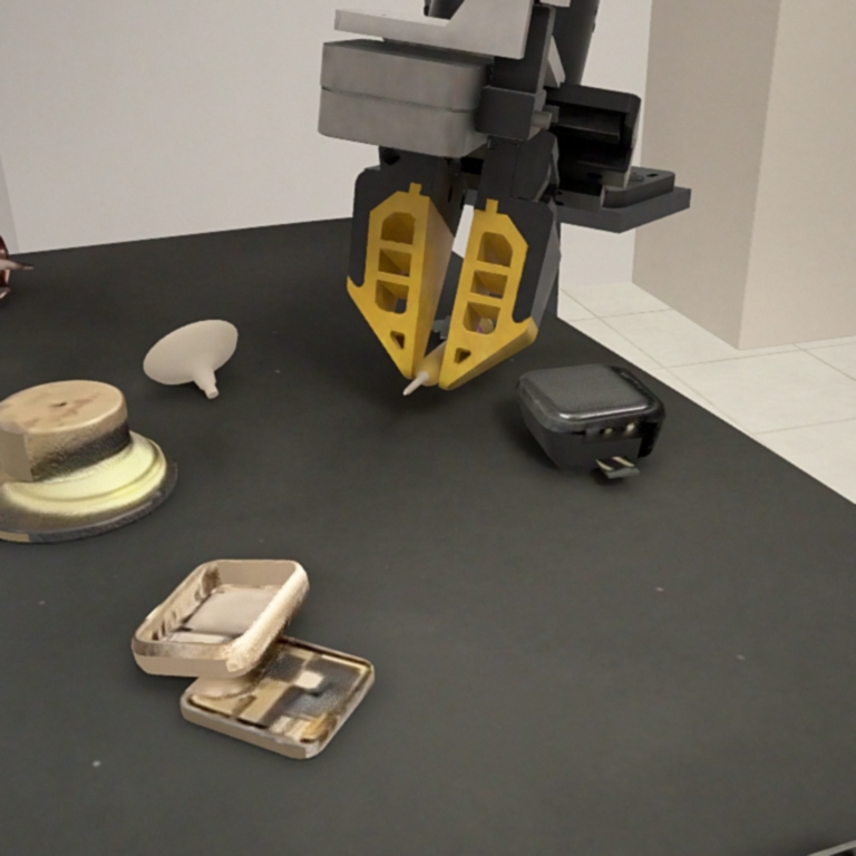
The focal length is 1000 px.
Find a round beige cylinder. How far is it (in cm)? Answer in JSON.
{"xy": [66, 444], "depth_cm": 29.5}
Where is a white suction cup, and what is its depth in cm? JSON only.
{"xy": [181, 354], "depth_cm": 37.8}
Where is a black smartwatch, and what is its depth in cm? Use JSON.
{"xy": [560, 404], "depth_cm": 32.4}
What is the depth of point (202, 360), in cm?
38.3
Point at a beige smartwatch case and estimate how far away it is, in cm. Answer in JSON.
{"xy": [196, 631], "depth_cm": 24.5}
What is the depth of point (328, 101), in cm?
26.2
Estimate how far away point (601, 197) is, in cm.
35.6
